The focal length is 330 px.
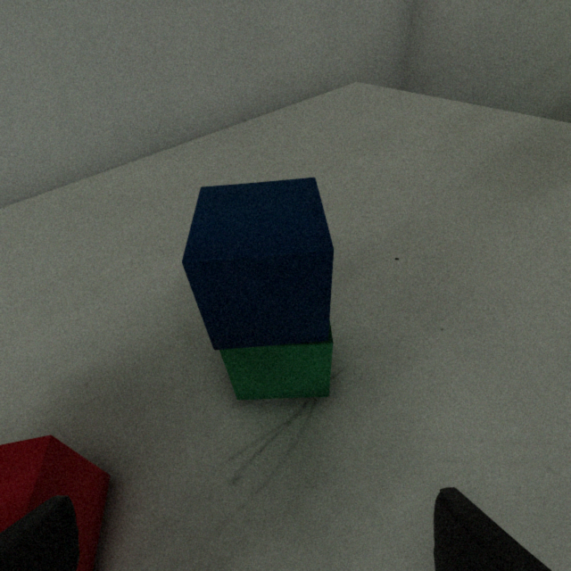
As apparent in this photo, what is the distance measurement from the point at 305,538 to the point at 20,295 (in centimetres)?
25.4

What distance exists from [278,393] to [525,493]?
0.12 meters

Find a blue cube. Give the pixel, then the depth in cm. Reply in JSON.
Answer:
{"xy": [276, 243], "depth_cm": 11.0}

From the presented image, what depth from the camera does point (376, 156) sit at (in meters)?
0.38

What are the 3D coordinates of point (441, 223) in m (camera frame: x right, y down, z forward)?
(0.133, -0.053, 0.280)

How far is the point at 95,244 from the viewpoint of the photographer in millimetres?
288

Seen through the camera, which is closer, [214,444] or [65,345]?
[214,444]

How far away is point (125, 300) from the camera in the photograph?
23.7 centimetres

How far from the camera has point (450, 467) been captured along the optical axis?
14.9cm

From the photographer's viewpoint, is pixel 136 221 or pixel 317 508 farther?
pixel 136 221

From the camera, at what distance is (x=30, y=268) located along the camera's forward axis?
269 millimetres

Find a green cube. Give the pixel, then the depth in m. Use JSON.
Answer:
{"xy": [277, 381], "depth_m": 0.163}

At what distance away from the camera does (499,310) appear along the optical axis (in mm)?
210

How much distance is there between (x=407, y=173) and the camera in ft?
1.13

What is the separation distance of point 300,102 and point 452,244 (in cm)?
39.9

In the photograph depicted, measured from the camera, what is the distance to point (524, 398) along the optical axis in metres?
0.17

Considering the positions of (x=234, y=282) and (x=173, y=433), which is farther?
(x=173, y=433)

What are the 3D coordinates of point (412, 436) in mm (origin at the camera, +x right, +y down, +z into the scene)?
(62, 73, 159)

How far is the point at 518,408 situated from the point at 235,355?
0.475 ft
